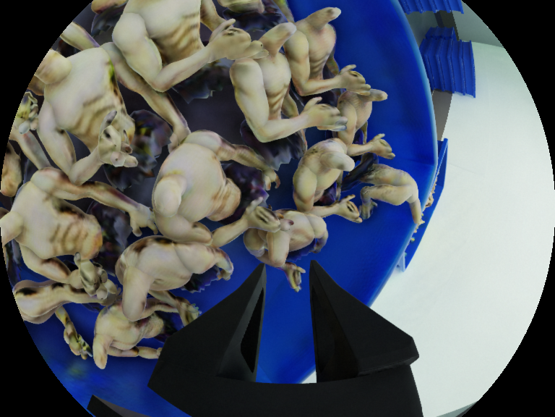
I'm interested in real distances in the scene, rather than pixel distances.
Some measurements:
| direct distance pixel (277, 298)–pixel (343, 81) | 0.291 m |
| further back: pixel (212, 114) or pixel (222, 32) | pixel (212, 114) |
| greater camera distance (pixel (76, 195), pixel (149, 208)) | pixel (149, 208) |
| farther item, pixel (343, 81) vs pixel (277, 298) | pixel (277, 298) |
| pixel (147, 174) depth from viewpoint | 0.102 m |
